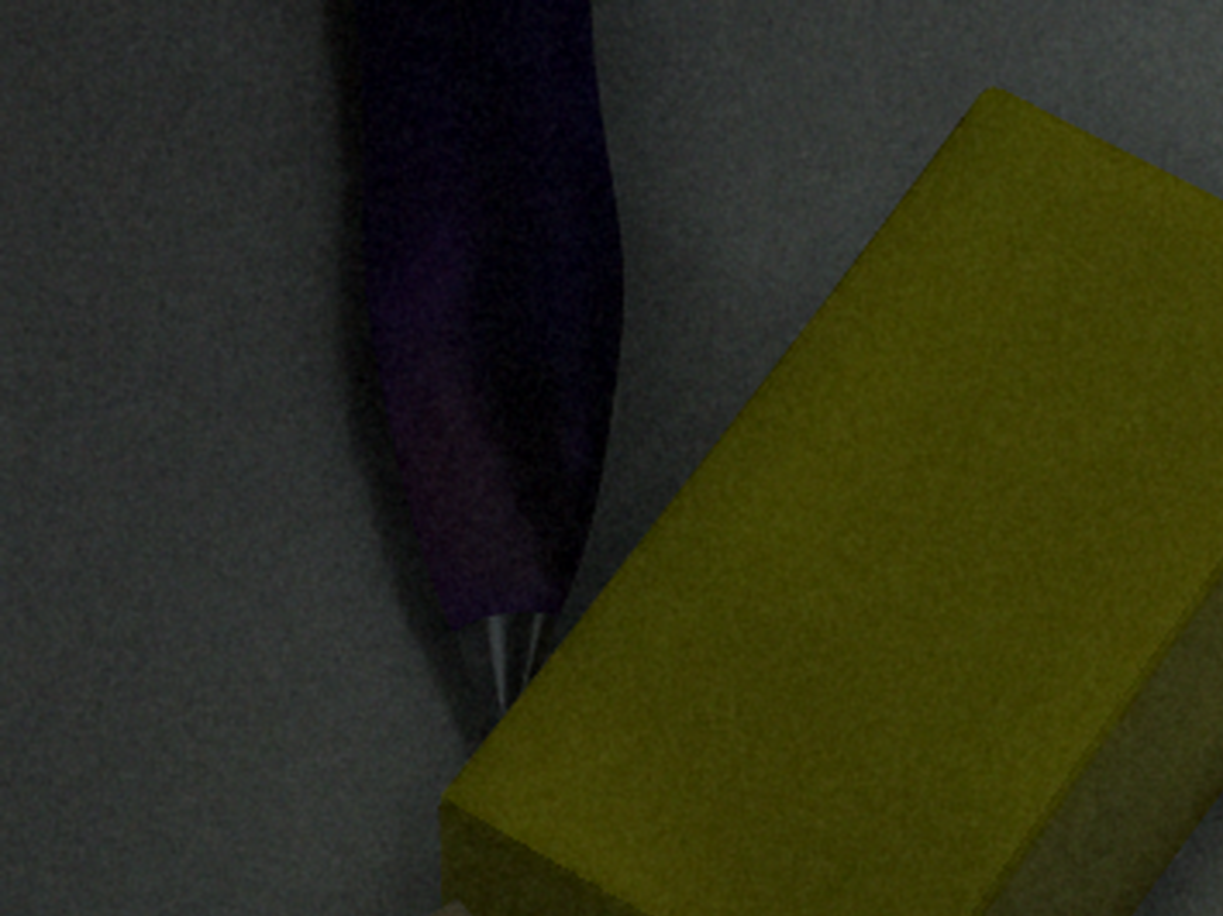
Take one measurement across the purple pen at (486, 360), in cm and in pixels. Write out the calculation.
Physical size ~ 1.5 cm
Endpoints: (375, 364), (619, 357)
Size in the image = sqrt((619 - 375)**2 + (364 - 357)**2) = 244 px
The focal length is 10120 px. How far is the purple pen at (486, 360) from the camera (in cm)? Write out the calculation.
Distance = focal length * physical size / size in the image = 10120 * 1.5 / 244 = 62.2 cm
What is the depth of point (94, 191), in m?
0.615
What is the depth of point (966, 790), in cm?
56.4
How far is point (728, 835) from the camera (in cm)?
56.1
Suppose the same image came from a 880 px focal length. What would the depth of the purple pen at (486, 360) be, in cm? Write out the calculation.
Distance = focal length * physical size / size in the image = 880 * 1.5 / 244 = 5.4 cm
